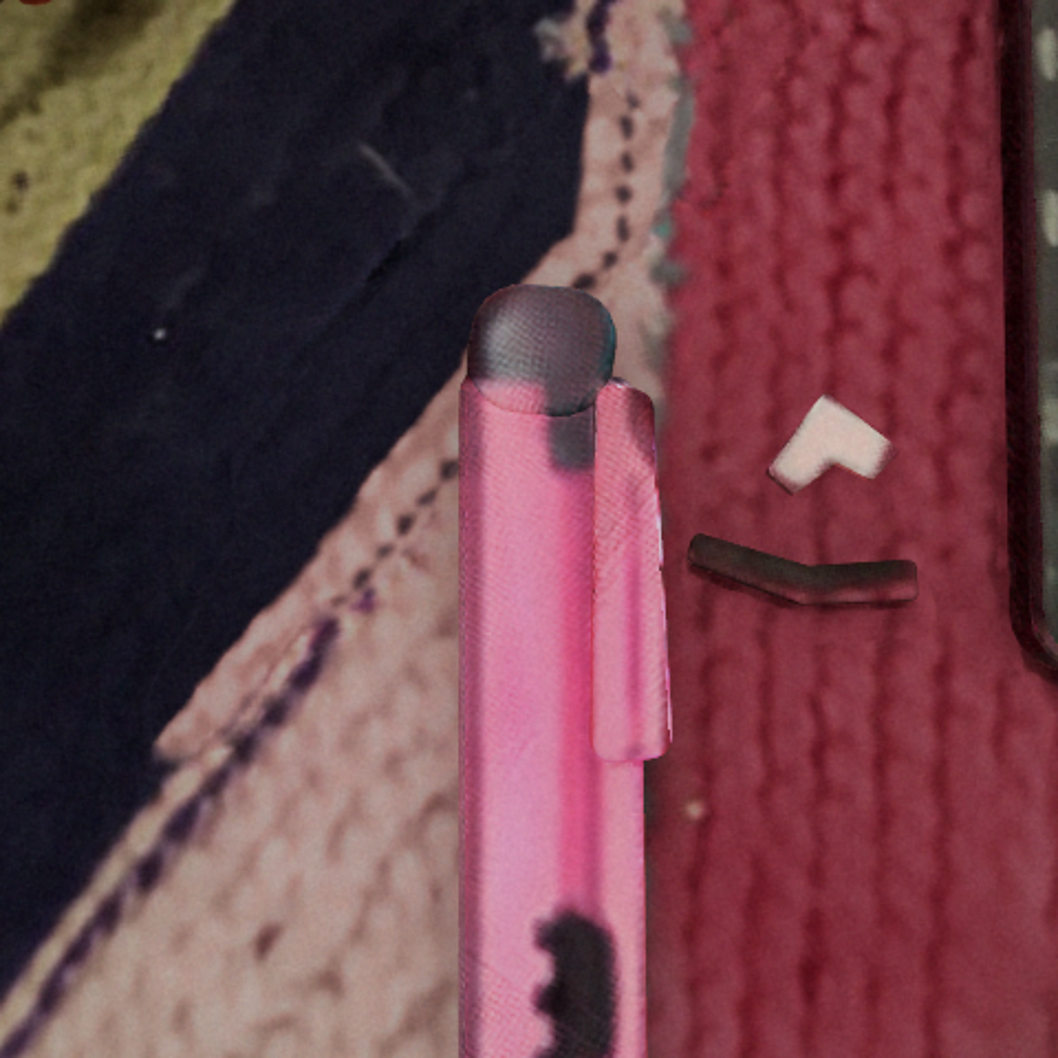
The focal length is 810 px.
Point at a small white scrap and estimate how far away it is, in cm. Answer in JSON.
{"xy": [869, 450], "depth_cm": 10.0}
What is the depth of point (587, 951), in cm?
7.1
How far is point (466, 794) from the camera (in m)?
0.072
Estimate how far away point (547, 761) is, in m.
0.072
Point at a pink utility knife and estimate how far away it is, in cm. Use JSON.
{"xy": [525, 660], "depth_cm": 7.3}
